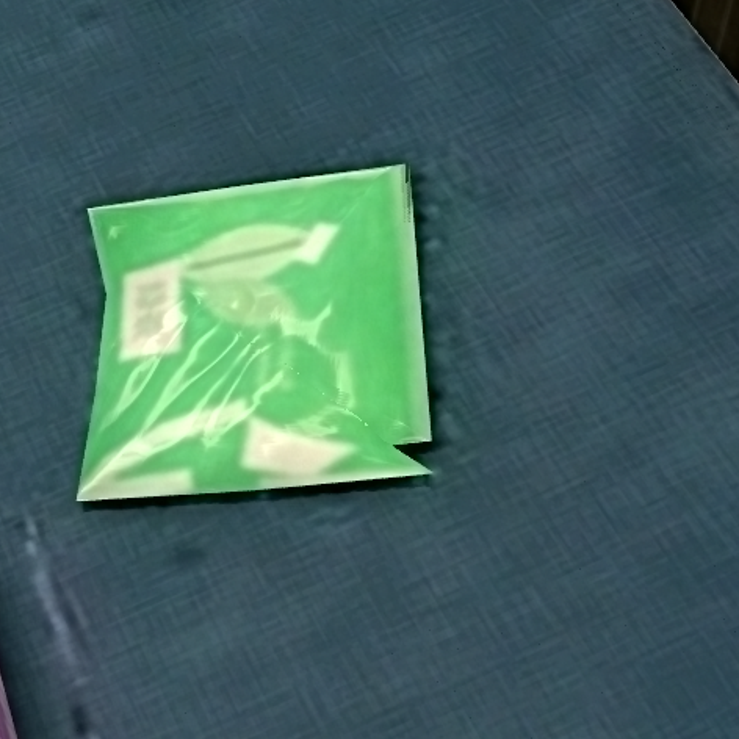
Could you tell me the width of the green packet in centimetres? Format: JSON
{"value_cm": 8.6}
